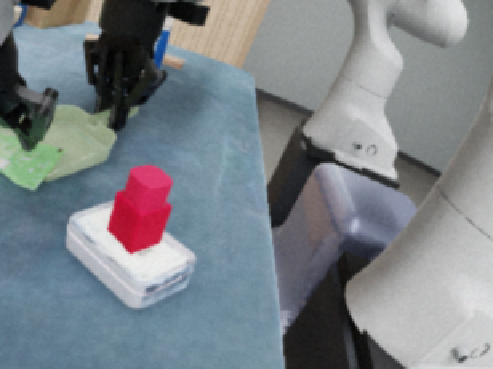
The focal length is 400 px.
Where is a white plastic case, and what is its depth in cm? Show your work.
Position in the image: (173, 267)
Edge pixels: (75, 213), (177, 292)
Apparent size = √((177 - 75)² + (292 - 213)²) = 129 px
Actual size ≈ 10.5 cm
Depth = focal length · actual size / apparent size = 400 · 10.5 / 129 = 32.6 cm
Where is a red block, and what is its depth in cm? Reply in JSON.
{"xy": [146, 189], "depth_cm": 26.9}
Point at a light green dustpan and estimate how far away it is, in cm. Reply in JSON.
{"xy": [88, 141], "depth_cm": 46.0}
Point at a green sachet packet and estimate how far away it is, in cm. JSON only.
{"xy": [10, 150], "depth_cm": 37.0}
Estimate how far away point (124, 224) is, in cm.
29.0
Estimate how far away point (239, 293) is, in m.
0.351
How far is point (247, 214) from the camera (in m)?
0.463
